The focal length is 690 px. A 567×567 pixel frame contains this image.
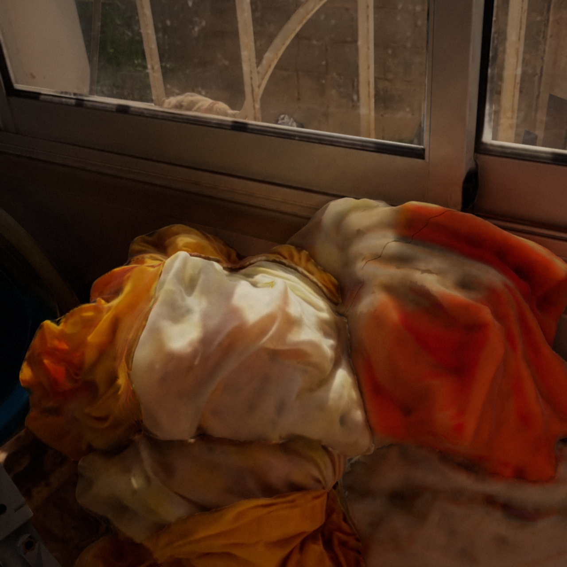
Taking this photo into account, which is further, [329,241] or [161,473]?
[329,241]

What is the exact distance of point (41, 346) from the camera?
0.550 m

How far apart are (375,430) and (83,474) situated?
236mm

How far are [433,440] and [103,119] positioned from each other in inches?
19.57

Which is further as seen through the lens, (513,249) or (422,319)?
(513,249)

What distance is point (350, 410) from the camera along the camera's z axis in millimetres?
457

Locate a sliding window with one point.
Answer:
[232, 182]

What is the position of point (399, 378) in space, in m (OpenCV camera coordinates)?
(0.075, 0.061, 0.447)

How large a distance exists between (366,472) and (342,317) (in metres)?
0.112

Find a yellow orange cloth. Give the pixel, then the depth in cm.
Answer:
[90, 378], 51.5 cm

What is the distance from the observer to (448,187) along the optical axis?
1.778ft

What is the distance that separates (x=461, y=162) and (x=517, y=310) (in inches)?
5.20

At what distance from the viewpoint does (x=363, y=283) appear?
497mm

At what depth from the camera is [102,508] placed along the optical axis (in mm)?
509

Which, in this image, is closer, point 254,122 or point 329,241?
point 329,241

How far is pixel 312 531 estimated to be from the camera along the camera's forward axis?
0.432 m

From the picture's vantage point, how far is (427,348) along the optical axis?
0.441 meters

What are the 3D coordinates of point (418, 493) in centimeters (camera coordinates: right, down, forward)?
(9.0, 14.1, 46.5)

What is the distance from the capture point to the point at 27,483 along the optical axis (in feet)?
1.851
